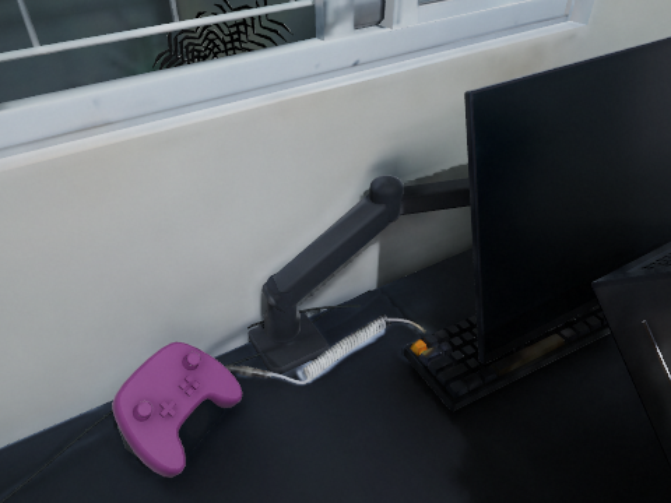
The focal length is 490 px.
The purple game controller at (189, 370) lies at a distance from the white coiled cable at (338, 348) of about 0.210 metres.
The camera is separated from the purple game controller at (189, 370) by 0.595 metres.
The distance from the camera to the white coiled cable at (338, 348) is 0.695 metres.
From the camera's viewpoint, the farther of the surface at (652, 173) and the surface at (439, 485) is the surface at (652, 173).
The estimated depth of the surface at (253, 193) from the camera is 0.600 metres.
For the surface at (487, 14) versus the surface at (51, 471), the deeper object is the surface at (487, 14).
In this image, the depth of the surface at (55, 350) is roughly 0.565 metres.
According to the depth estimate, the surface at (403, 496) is 0.552 metres from the camera.
